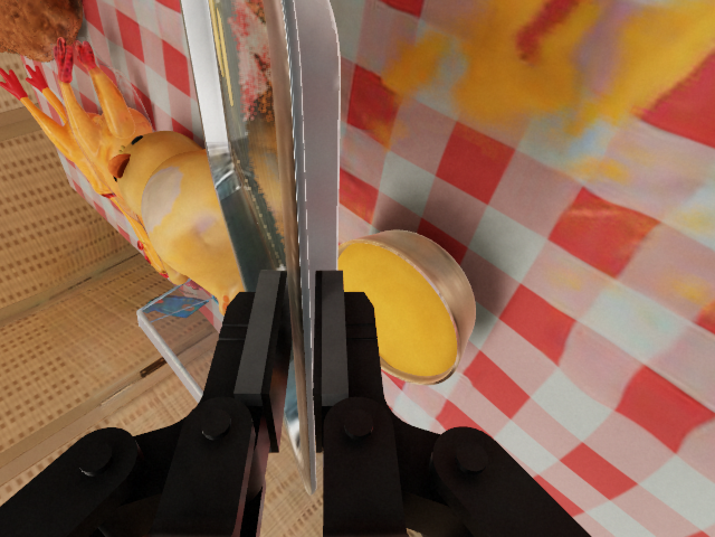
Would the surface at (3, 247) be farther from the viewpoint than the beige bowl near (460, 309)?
yes
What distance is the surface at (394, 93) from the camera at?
297 millimetres
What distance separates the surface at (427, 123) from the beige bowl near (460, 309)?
117 millimetres
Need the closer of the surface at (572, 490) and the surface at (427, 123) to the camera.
the surface at (427, 123)
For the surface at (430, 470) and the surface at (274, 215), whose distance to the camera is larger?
the surface at (274, 215)
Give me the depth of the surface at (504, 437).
392 millimetres
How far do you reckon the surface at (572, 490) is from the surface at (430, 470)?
357 millimetres
